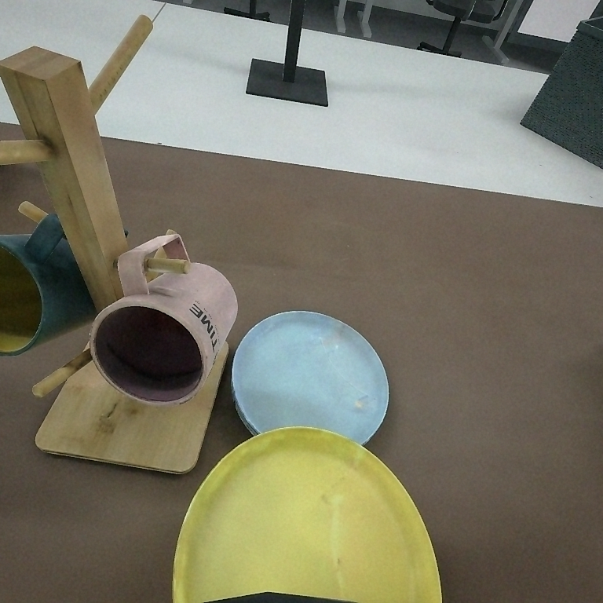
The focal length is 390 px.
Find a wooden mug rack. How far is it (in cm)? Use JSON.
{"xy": [96, 226], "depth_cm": 23.4}
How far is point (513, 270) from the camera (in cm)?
66.7
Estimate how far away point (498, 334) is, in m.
0.571
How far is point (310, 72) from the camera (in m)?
1.035
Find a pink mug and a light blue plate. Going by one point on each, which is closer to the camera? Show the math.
Pink mug: pixel (158, 352), depth: about 32.6 cm
Light blue plate: pixel (328, 375), depth: about 46.5 cm
Depths: 32.6 < 46.5
Closer: pink mug
